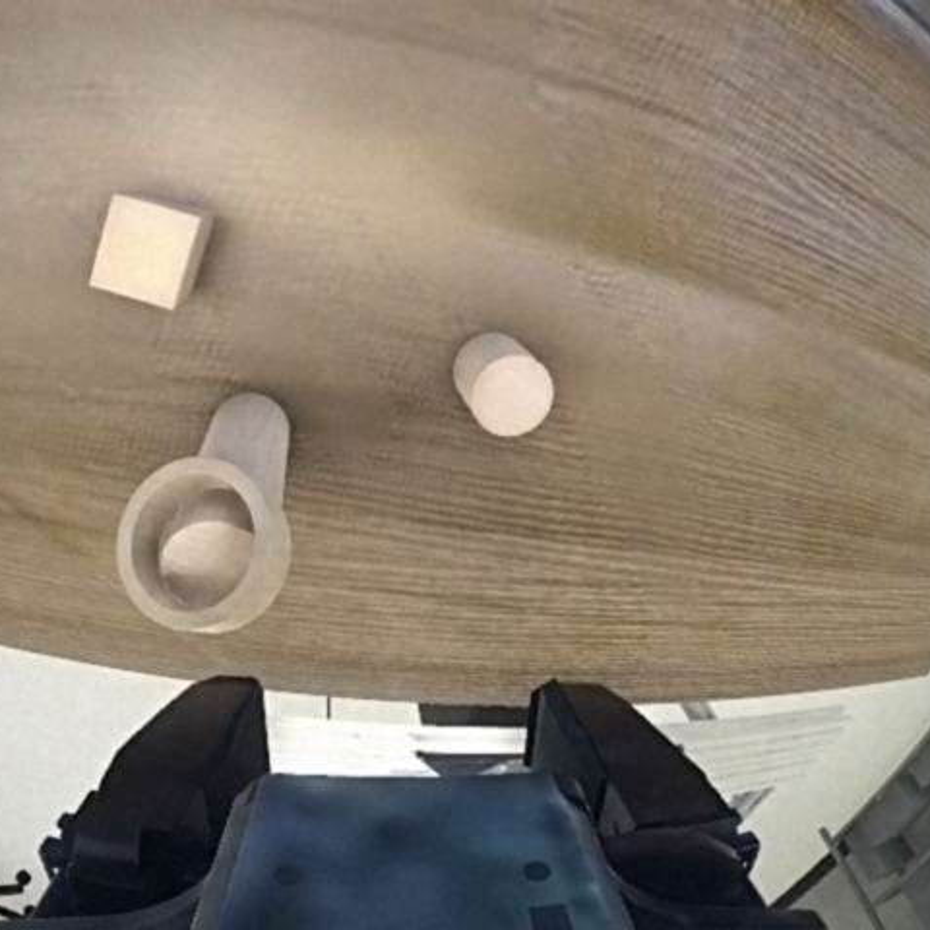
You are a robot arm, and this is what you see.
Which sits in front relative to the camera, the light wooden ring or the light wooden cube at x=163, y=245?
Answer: It's the light wooden ring.
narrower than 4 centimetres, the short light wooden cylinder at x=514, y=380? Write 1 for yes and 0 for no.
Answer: 1
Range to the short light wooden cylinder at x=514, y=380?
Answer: 20.1 centimetres, roughly.
